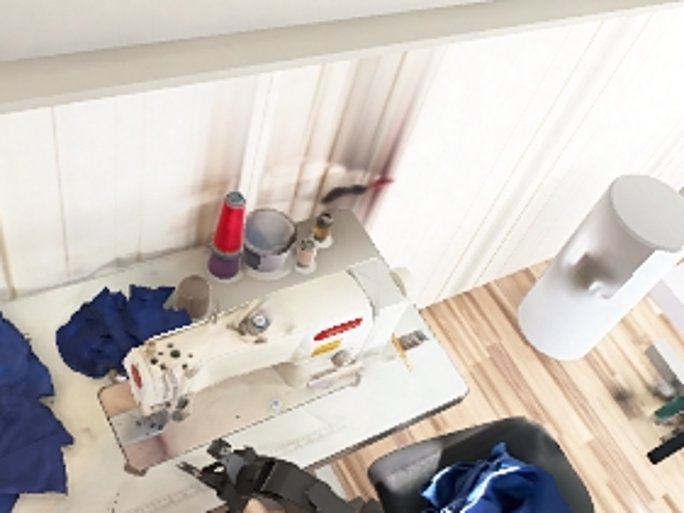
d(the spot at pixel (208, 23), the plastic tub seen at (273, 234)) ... 0.49 metres
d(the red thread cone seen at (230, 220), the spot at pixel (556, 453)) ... 1.06 metres
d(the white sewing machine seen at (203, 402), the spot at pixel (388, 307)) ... 0.40 metres
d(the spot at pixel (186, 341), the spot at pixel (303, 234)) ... 0.55 metres
